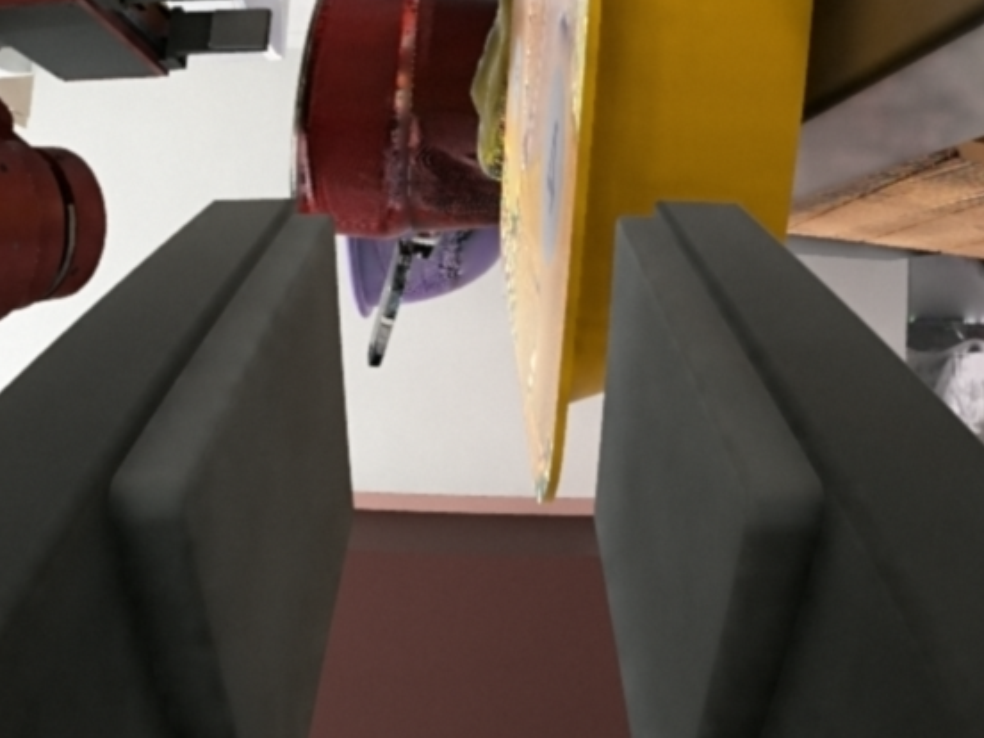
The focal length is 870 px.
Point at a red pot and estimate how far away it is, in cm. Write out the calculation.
Pixel: (352, 77)
Opposite edges: (301, 57), (413, 61)
Size in pixels = sqrt((413 - 301)^2 + (61 - 57)^2) = 112 px
True size: about 6.8 cm
Distance = focal length * true size / size in pixels = 870 * 6.8 / 112 = 52.8 cm
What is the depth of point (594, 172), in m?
0.110
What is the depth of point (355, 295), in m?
0.789
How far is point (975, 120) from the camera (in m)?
0.115
